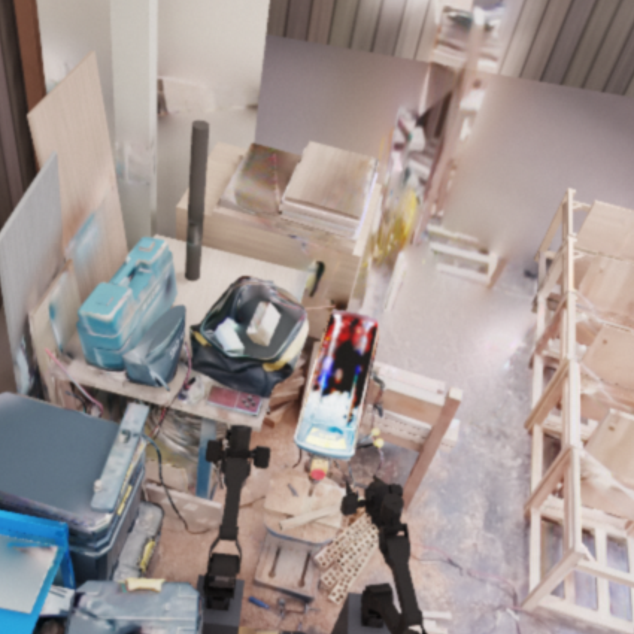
What's the z-distance of the wooden furniture @ [427, 393] from the camera? Reply in plain English.
2.54m or so.
Check whether the distance from the camera to the teal tool case @ [103, 319] is below 4.1m. Write 1 for yes and 0 for no.
1
Tell me the distance between the camera and the surface at [314, 525]. Reply in plain English.
About 2.39m from the camera.
Distance, the teal tool case @ [103, 319] to the surface at [102, 148]? Reply in plain English.
Around 0.68m.
What's the as-the-crow-flies distance from the wooden furniture @ [427, 393] to the surface at [554, 607]? Reply in plain English.
Looks like 0.98m.
The surface at [263, 18] is less than 5.9m from camera, true? Write 1 for yes and 0 for no.
1
dist the surface at [314, 525] to the surface at [412, 475]? Reply in plain English.
Best guess: 0.56m.
